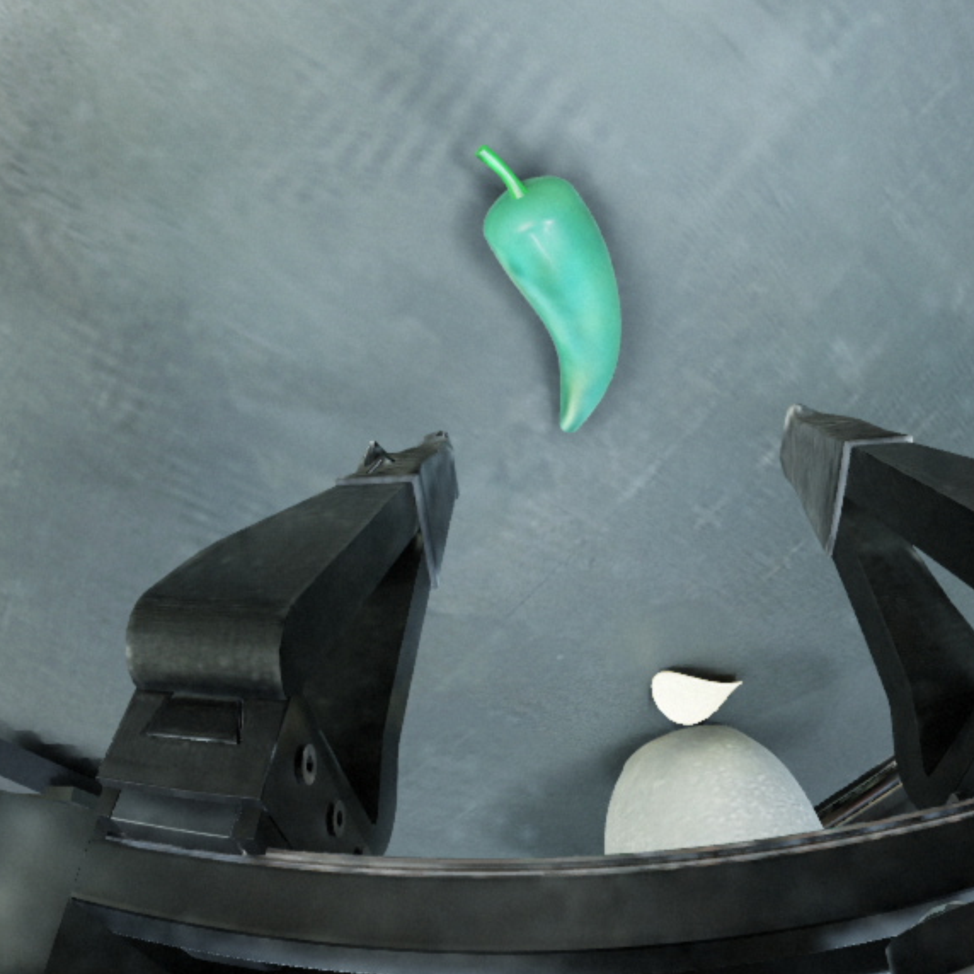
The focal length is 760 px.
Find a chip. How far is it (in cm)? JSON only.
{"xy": [687, 709], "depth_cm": 35.7}
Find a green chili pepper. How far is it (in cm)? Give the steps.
Pixel: (574, 300)
Endpoints: (521, 291), (609, 255)
Apparent span = √((609 - 521)² + (291 - 255)²) = 95 px
Real span ≈ 2.7 cm
Depth = focal length × real span / apparent span = 760 × 2.7 / 95 = 21.6 cm
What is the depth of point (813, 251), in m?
0.238
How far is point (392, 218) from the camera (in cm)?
21.5
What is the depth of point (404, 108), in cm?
19.7
